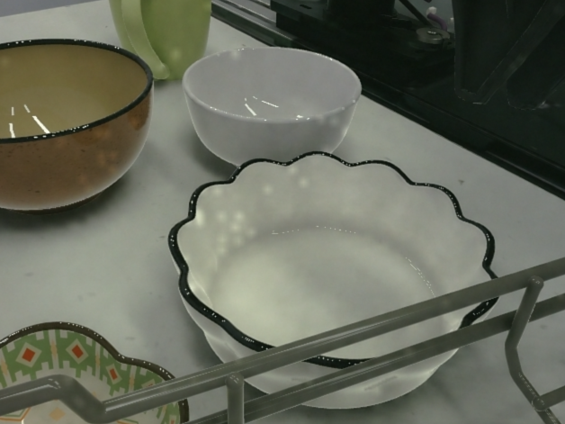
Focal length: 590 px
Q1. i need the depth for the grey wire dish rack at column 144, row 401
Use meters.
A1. The grey wire dish rack at column 144, row 401 sits about 0.142 m away.

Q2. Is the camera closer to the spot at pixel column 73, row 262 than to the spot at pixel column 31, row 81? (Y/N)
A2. Y

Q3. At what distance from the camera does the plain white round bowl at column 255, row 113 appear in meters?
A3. The depth is 0.419 m.

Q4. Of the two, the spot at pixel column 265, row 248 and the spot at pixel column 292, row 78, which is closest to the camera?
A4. Pretty sure it's the spot at pixel column 265, row 248.

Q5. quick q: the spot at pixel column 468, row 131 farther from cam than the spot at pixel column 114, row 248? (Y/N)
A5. Y

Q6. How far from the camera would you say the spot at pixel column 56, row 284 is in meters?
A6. Depth: 0.291 m.

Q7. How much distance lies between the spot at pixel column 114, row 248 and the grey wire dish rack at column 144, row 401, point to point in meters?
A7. About 0.183 m.

